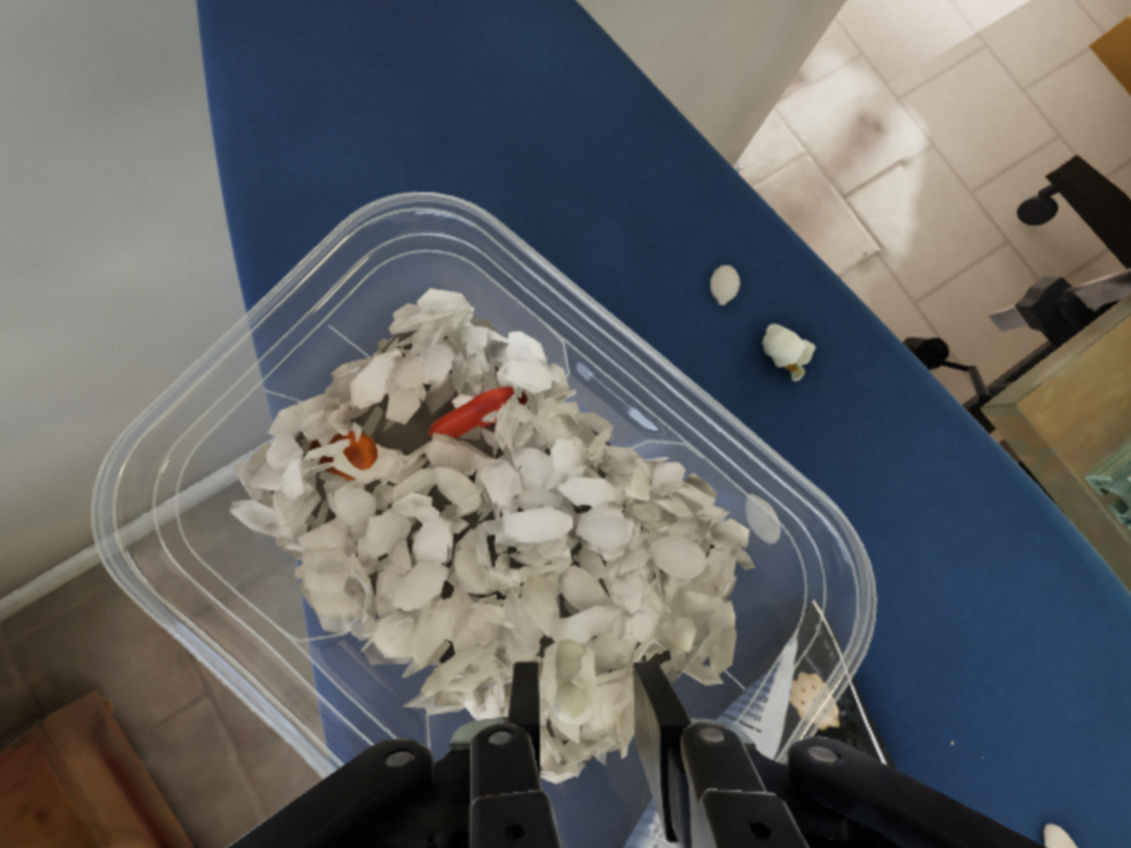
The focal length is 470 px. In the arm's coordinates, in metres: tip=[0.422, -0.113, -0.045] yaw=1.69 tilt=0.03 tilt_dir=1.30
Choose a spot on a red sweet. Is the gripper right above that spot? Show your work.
Red sweet: at (466, 413)
Going straight down, the gripper lands at: (583, 684)
Gap right in the picture ≈ -0.037 m
Gap up in the picture ≈ 0.083 m
Picture right, in the arm's axes = (cos(yaw), sin(yaw)) = (cos(1.69), sin(1.69)) = (-0.119, 0.993)
Picture up, in the arm's axes = (-sin(yaw), cos(yaw)) = (-0.993, -0.119)
Move = gap right × picture right + gap up × picture up = -0.037 × (-0.119, 0.993) + 0.083 × (-0.993, -0.119) = (-0.078, -0.047) m
Target = tip + move = (0.422, -0.113) + (-0.078, -0.047) = (0.344, -0.160) m
Distance to move = √((-0.078)² + (-0.047)²) = 0.091 m
Lined up (within 0.02 m)? 0.091 ≥ 0.02, so no
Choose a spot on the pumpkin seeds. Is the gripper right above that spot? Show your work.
Pumpkin seeds: at (635, 628)
Going straight down, the gripper lands at: (583, 684)
Gap right in the picture ≈ 0.016 m
Gap up in the picture ≈ 0.015 m
Picture right, in the arm's axes = (cos(yaw), sin(yaw)) = (cos(1.69), sin(1.69)) = (-0.119, 0.993)
Picture up, in the arm's axes = (-sin(yaw), cos(yaw)) = (-0.993, -0.119)
Move = gap right × picture right + gap up × picture up = 0.016 × (-0.119, 0.993) + 0.015 × (-0.993, -0.119) = (-0.017, 0.014) m
Target = tip + move = (0.422, -0.113) + (-0.017, 0.014) = (0.405, -0.099) m
Distance to move = √((-0.017)² + 0.014²) = 0.022 m
Lined up (within 0.02 m)? 0.022 ≥ 0.02, so no
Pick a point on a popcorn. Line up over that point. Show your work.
Popcorn: at (785, 350)
Going straight down, the gripper lands at: (583, 684)
Gap right in the picture ≈ 0.088 m
Gap up in the picture ≈ 0.112 m
Picture right, in the arm's axes = (cos(yaw), sin(yaw)) = (cos(1.69), sin(1.69)) = (-0.119, 0.993)
Picture up, in the arm's axes = (-sin(yaw), cos(yaw)) = (-0.993, -0.119)
Move = gap right × picture right + gap up × picture up = 0.088 × (-0.119, 0.993) + 0.112 × (-0.993, -0.119) = (-0.122, 0.074) m
Target = tip + move = (0.422, -0.113) + (-0.122, 0.074) = (0.300, -0.039) m
Distance to move = √((-0.122)² + 0.074²) = 0.143 m
Lined up already (within 0.02 m)? 0.143 ≥ 0.02, so no
